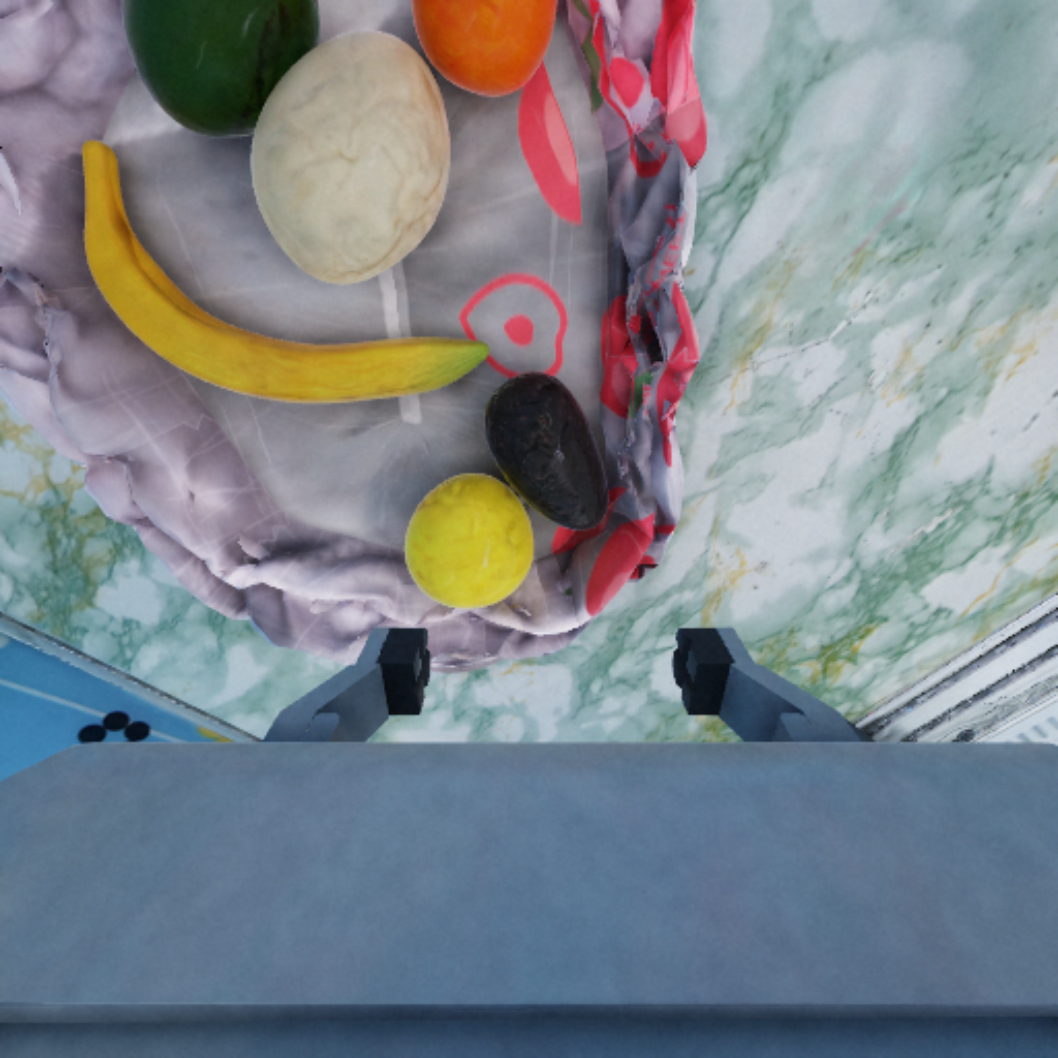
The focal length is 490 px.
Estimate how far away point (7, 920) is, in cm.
6.5
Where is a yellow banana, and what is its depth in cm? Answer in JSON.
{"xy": [180, 335], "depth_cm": 22.9}
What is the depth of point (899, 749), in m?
0.089
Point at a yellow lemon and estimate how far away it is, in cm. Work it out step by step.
Location: (447, 558)
Edge pixels: (424, 498), (515, 588)
Apparent size = sqrt((515 - 424)**2 + (588 - 498)**2) = 128 px
Actual size ~ 6.7 cm
Depth = focal length * actual size / apparent size = 490 * 6.7 / 128 = 25.6 cm
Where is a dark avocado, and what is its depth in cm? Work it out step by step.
Location: (538, 463)
Edge pixels: (510, 378), (585, 528)
Apparent size = sqrt((585 - 510)**2 + (528 - 378)**2) = 168 px
Actual size ~ 8.4 cm
Depth = focal length * actual size / apparent size = 490 * 8.4 / 168 = 24.5 cm
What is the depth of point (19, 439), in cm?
28.5
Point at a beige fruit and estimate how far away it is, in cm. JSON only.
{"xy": [346, 106], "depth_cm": 16.5}
